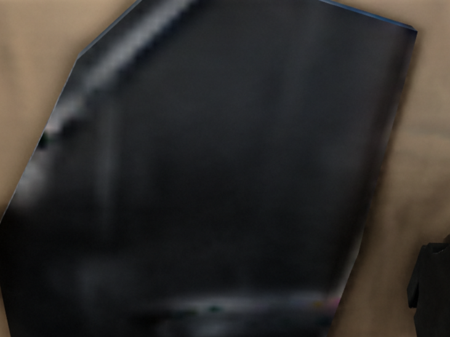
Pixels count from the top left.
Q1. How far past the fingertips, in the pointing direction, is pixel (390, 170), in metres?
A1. 0.009 m.

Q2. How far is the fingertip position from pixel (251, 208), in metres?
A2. 0.012 m.

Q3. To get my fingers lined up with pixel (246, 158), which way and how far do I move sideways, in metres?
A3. Right 0.007 m.

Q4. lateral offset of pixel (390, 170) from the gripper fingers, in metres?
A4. Right 0.028 m.

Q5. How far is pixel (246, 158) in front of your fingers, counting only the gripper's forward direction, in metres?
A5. 0.005 m.

